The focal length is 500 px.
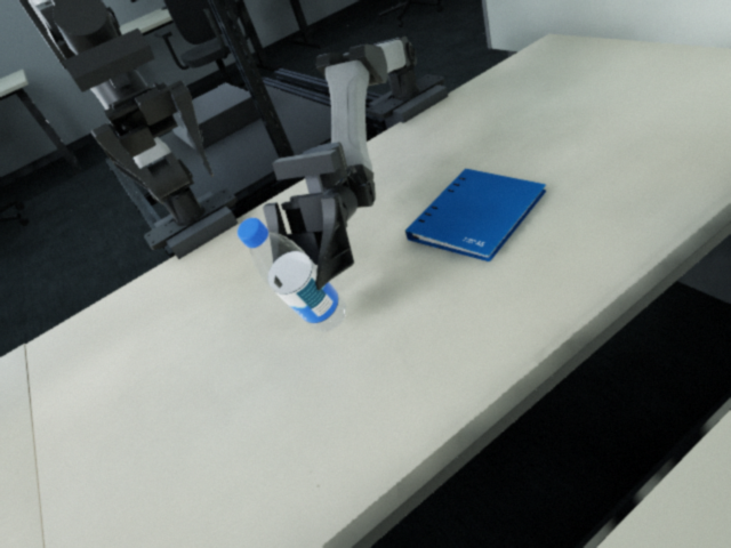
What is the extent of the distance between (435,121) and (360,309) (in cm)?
58.1

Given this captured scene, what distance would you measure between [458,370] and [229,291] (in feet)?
1.468

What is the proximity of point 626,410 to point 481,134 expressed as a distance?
815mm

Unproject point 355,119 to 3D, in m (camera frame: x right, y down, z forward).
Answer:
(-0.016, -0.256, 0.825)

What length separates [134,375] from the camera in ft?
2.553

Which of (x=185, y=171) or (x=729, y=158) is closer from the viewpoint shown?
(x=729, y=158)

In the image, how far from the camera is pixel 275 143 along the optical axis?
1146mm

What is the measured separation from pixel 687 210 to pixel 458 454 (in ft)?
1.572

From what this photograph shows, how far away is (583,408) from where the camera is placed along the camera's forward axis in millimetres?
1321

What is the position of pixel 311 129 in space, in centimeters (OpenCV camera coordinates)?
(-14.5, -38.5, 132.8)

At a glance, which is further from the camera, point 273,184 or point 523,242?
point 273,184

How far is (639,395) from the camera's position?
1.302 meters

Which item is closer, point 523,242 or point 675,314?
point 523,242

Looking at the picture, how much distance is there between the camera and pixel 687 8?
101.4cm

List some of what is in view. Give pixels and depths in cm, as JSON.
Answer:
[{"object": "water bottle", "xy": [297, 271], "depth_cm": 60.1}, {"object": "blue binder", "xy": [495, 209], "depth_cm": 79.8}]

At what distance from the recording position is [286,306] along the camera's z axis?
2.607 feet

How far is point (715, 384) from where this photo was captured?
1266 mm

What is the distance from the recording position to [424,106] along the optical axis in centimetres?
118.1
